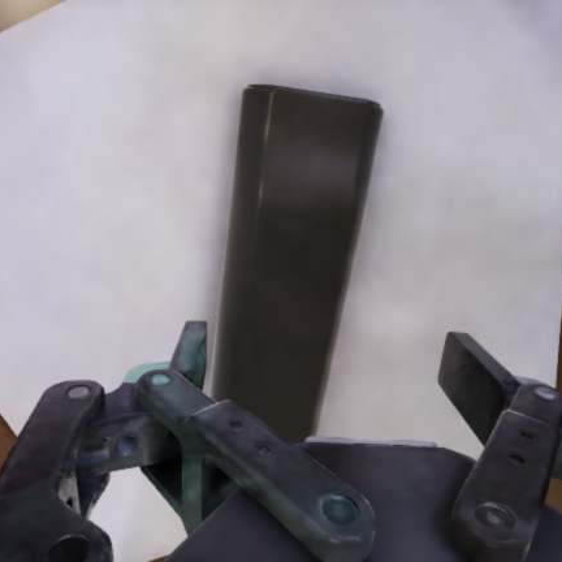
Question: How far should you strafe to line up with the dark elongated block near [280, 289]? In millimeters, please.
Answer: left 15 mm

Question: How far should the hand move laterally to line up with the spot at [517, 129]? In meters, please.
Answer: right 0.084 m

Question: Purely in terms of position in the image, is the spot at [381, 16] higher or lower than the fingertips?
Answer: higher

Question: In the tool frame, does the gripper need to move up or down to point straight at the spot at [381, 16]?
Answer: up

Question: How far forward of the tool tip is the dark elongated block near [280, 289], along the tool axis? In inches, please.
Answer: 0.3 in

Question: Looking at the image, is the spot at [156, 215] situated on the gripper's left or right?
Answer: left

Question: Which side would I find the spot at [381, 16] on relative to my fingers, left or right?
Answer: right

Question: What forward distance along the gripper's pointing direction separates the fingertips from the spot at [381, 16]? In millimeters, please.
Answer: 32 mm

